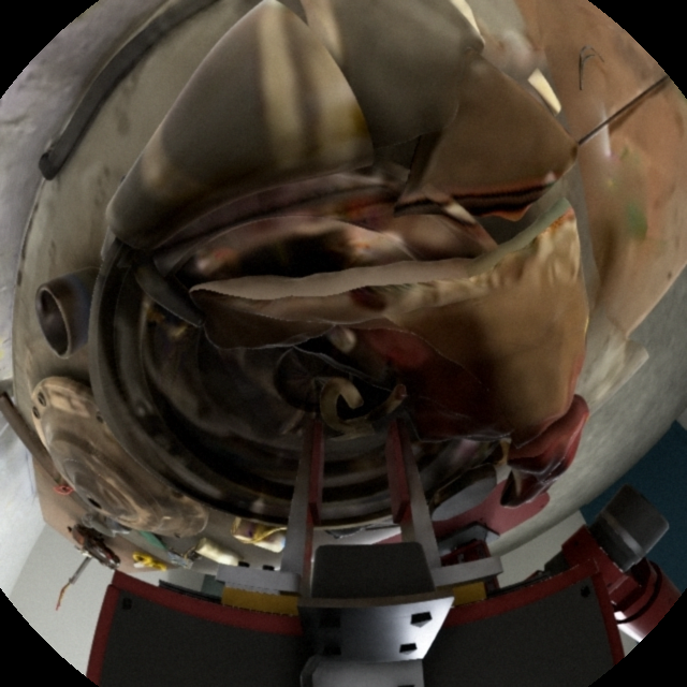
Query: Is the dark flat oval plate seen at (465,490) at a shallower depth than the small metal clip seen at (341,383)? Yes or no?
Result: No.
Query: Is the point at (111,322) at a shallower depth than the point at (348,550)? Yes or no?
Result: No.
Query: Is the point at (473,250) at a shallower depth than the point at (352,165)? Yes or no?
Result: No.
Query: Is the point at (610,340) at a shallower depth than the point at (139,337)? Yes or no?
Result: No.
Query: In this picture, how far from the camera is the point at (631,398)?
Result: The picture puts the point at (631,398) at a depth of 34.1 inches.
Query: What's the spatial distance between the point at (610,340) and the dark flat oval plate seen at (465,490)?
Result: A string stretched from the point at (610,340) to the dark flat oval plate seen at (465,490) would measure 6.5 inches.
